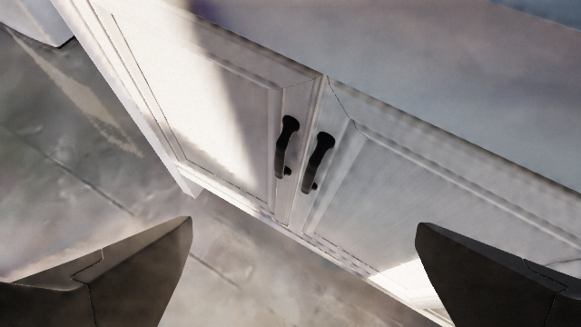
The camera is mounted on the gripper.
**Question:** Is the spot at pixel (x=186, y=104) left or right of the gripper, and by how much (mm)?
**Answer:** left by 138

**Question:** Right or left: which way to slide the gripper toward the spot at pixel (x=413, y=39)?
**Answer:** right

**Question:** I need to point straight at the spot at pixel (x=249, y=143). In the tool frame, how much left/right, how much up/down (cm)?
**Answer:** left by 5.5; down by 2.8

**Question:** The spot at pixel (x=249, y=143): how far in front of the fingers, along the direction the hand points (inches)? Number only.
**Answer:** 11.4

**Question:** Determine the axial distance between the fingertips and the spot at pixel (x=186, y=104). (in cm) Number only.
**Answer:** 30.5

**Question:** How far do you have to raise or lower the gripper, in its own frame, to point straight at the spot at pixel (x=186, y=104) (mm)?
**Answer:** up by 24

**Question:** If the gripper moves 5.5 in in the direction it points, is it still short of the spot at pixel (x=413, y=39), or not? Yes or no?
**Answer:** no

